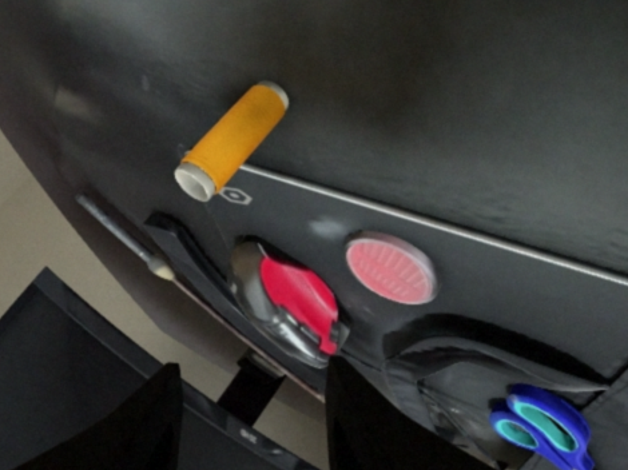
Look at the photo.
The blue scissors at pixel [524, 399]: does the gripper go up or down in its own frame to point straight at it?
To aim directly at the blue scissors at pixel [524, 399], the end effector must shift, in its own frame, down.
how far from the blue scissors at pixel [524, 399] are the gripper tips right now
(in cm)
I estimate 22.8 cm.
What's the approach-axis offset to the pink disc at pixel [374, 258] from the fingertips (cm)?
About 11.7 cm along the axis.
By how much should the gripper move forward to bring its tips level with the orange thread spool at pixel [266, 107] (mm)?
Approx. 103 mm.
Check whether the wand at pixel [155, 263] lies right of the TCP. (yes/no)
No
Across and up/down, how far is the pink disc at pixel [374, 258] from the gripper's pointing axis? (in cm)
To line the gripper up with the pink disc at pixel [374, 258] in its own frame, it should move 5.7 cm right and 3.1 cm down.
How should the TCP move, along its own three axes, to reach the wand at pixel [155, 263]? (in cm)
Move 10.6 cm left, 14.8 cm down and 31.6 cm forward.
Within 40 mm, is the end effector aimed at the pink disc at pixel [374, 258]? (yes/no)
No
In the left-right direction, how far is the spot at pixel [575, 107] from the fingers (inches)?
3.9 in right, roughly.
